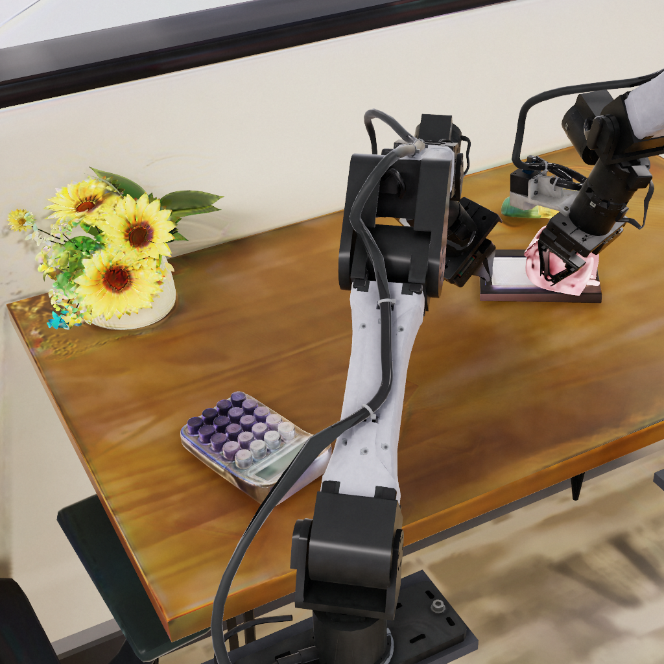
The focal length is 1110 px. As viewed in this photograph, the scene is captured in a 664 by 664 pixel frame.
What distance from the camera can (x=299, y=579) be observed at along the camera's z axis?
907 mm

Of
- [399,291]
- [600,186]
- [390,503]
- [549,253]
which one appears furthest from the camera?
[549,253]

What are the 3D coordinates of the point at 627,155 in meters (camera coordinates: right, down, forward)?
(0.338, -0.202, 1.271)

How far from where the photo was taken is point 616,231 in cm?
139.0

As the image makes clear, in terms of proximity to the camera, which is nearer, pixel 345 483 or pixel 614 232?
pixel 345 483

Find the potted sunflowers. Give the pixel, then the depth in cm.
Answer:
(111, 286), 132.7 cm

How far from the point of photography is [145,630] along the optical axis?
3.722ft

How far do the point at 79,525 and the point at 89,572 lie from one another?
0.068 metres

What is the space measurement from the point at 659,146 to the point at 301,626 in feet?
2.264

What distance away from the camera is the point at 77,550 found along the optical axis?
123.9 centimetres

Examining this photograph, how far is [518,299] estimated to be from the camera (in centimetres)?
142.4

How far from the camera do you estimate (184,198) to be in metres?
1.400

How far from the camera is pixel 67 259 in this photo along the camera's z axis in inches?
52.79

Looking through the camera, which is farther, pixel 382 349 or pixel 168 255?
pixel 168 255

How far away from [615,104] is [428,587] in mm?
579

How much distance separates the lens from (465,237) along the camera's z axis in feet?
4.314

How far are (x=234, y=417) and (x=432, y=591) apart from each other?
1.035 ft

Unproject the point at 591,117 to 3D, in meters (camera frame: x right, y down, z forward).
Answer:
(0.307, -0.254, 1.316)
